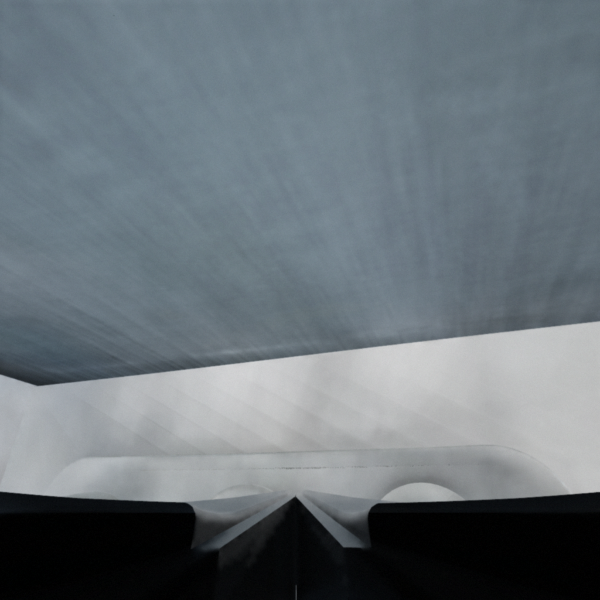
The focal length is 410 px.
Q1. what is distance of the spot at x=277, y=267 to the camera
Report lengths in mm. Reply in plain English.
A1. The spot at x=277, y=267 is at a depth of 106 mm.

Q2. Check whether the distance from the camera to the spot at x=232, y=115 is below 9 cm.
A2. Yes

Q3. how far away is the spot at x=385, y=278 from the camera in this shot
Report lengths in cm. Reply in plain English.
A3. In camera coordinates, the spot at x=385, y=278 has a depth of 10.9 cm.

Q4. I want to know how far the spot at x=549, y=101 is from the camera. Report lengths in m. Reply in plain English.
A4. Seen from the camera, the spot at x=549, y=101 lies at a depth of 0.062 m.

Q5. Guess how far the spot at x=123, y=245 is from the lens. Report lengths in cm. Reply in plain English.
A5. Seen from the camera, the spot at x=123, y=245 lies at a depth of 10.0 cm.

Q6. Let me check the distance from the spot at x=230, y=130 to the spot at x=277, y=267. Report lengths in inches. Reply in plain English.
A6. The spot at x=277, y=267 lies at a distance from the spot at x=230, y=130 of about 1.7 in.

